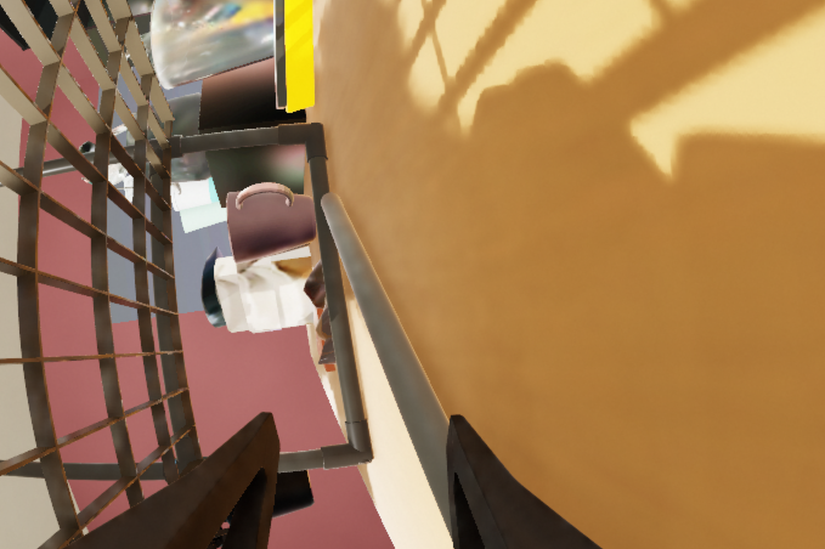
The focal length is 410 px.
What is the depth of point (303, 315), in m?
0.697
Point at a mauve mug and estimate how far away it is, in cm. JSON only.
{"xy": [264, 209], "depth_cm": 44.7}
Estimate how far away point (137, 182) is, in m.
0.209
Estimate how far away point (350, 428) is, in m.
0.290
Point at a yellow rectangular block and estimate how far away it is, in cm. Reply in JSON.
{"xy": [301, 63], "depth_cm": 34.1}
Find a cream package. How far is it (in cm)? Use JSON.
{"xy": [256, 313], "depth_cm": 64.9}
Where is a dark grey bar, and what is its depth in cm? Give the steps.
Position in the image: (402, 368)
Opposite edges: (382, 370), (416, 356)
Apparent size = √((416 - 382)² + (370 - 356)²) = 37 px
Actual size ≈ 1.3 cm
Depth = focal length · actual size / apparent size = 410 · 1.3 / 37 = 14.4 cm
